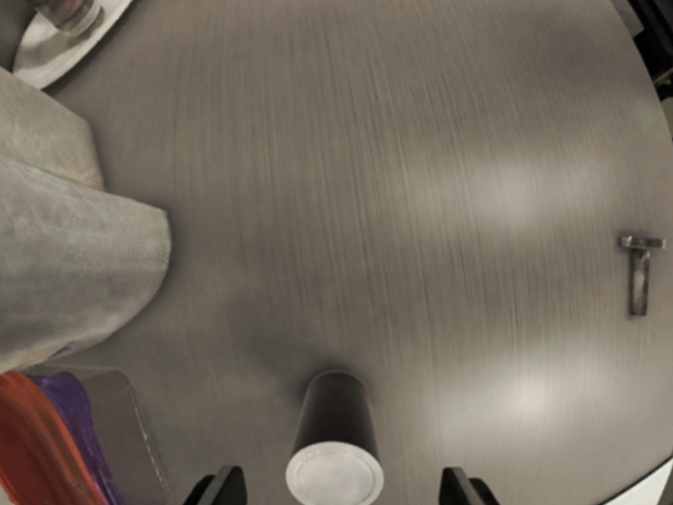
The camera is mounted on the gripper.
Kindly provide the distance between point 195,206 and the tall cylindrical container at 81,12. In meters, please. 0.265
Need depth of the tall cylindrical container at 81,12 from the camera. In meters, please. 0.180
Distance of point 111,308 from the lens in meters? 0.157
Find the real distance, not the image one, between the black spice jar at 335,407 and point 72,274. In meters, please. 0.141
How far from the camera would you say the black spice jar at 335,407 is in meters? 0.140
Given point 2,340 and point 195,206, return the one closer to the camera. point 2,340
Please report the distance between the lens and point 467,442. In meters, please. 0.192
